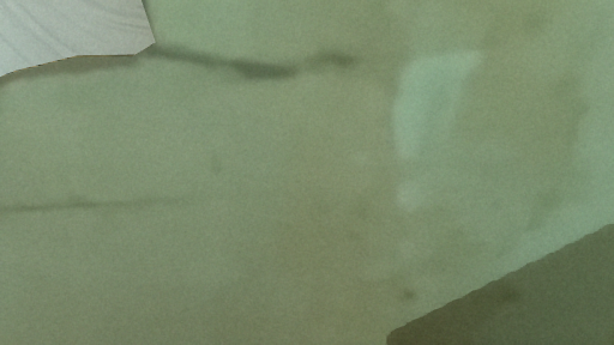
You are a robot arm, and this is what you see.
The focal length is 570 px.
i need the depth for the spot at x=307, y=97 0.096 m
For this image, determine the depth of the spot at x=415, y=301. 0.112 m
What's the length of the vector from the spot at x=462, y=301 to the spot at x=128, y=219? 0.066 m
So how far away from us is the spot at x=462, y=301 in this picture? 0.112 m
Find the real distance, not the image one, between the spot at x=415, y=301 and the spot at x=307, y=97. 0.046 m
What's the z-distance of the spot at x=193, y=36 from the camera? 0.092 m
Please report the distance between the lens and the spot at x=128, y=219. 0.105 m
